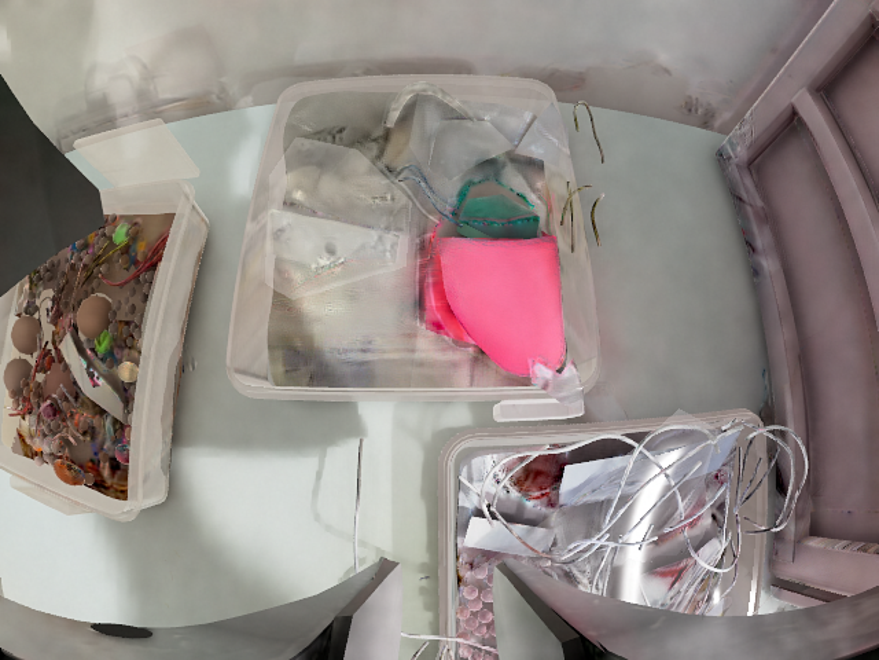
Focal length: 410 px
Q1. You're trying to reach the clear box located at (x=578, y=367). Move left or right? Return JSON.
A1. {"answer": "right"}

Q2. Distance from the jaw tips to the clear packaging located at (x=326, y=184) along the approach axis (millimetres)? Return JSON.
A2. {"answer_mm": 114}

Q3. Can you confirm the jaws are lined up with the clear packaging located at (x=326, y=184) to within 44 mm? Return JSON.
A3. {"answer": false}

